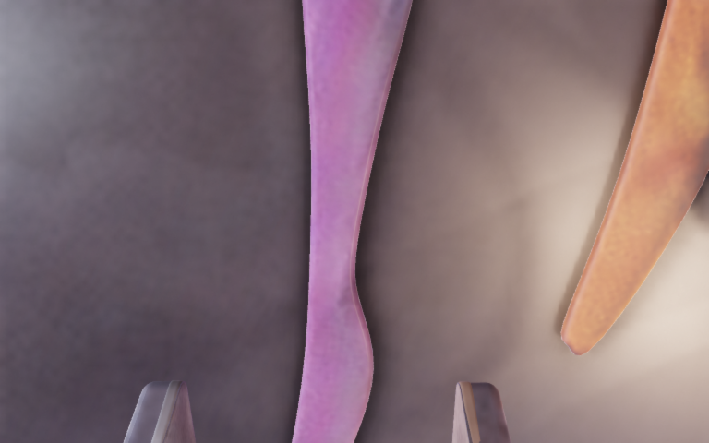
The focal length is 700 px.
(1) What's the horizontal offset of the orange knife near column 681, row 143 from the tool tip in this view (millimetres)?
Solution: About 89 mm right, I think.
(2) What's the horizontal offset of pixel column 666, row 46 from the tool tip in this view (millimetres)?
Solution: About 82 mm right, I think.
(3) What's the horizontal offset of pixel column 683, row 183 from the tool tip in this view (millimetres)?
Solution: About 91 mm right, I think.
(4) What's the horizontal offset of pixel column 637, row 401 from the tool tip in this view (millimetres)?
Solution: About 90 mm right, I think.
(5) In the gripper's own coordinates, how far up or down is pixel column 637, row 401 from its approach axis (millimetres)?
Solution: Go 64 mm down.
